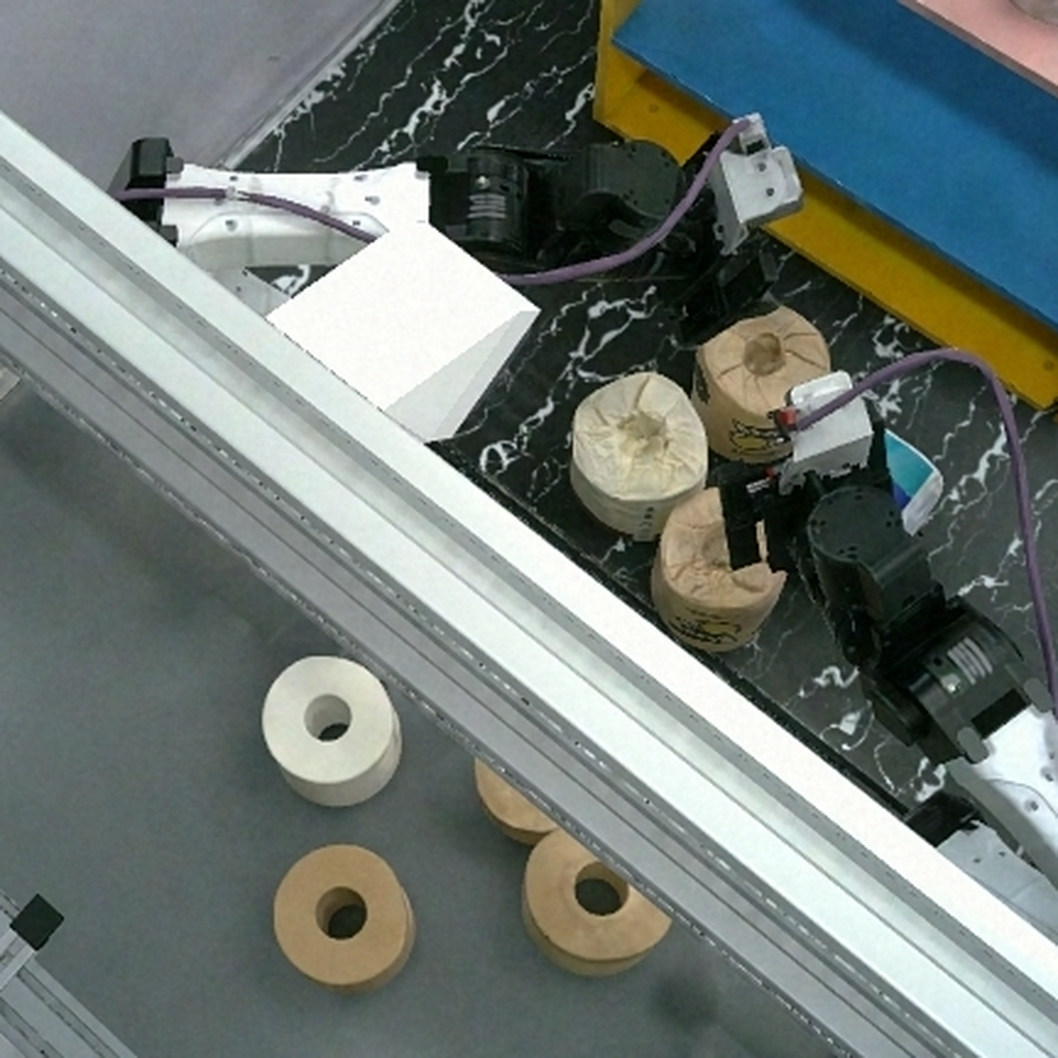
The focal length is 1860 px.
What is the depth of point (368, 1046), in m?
1.481
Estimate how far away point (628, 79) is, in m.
1.713
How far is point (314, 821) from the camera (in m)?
1.542
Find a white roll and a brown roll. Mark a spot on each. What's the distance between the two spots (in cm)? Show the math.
White roll: pixel (329, 770), depth ≈ 145.1 cm
Brown roll: pixel (380, 934), depth ≈ 140.8 cm
Difference in the image plane ≈ 12.6 cm
Depth difference = 145.1 - 140.8 = 4.3 cm
Distance = sqrt(difference in the image plane^2 + depth difference^2) = sqrt(12.6^2 + 4.3^2) = 13.3 cm
